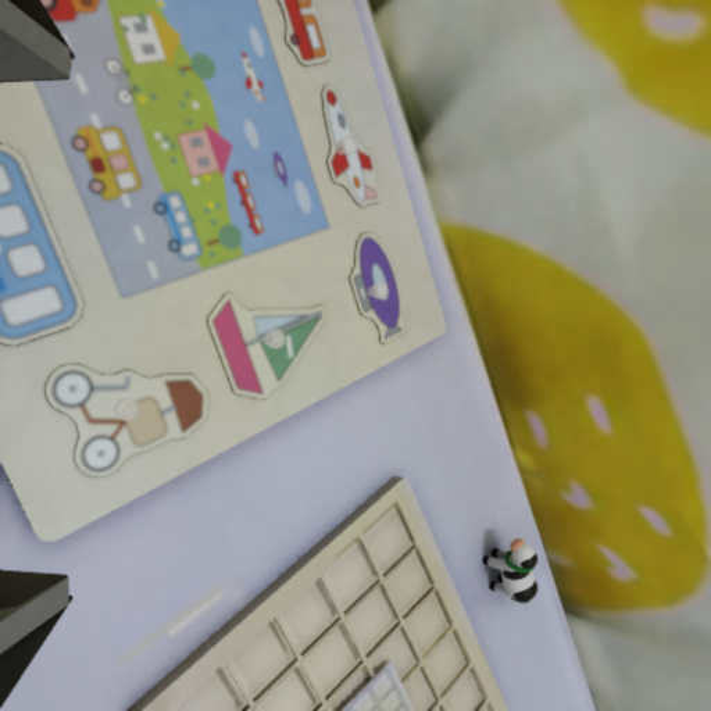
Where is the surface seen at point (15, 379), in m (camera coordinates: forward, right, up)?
(0.223, -0.123, -0.009)

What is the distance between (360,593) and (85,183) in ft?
0.759

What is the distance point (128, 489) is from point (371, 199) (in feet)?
0.603

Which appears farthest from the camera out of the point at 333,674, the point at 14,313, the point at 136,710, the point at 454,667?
the point at 454,667

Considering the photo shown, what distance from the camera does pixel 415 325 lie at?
0.339m

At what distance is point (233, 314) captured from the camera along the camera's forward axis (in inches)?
10.77

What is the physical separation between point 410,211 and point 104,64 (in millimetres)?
165

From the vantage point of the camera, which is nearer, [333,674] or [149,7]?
[149,7]

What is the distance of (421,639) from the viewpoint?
0.341 meters

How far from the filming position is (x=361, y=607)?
0.317 meters

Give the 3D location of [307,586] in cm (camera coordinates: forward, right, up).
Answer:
(29.5, -2.3, -11.1)

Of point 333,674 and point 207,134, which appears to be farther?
point 333,674

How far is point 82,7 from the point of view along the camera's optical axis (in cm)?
23.9

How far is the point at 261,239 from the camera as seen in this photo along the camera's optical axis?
0.283m

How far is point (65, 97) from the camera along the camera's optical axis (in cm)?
23.5

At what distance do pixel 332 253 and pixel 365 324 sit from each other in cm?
4.0

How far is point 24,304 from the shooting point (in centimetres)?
22.4
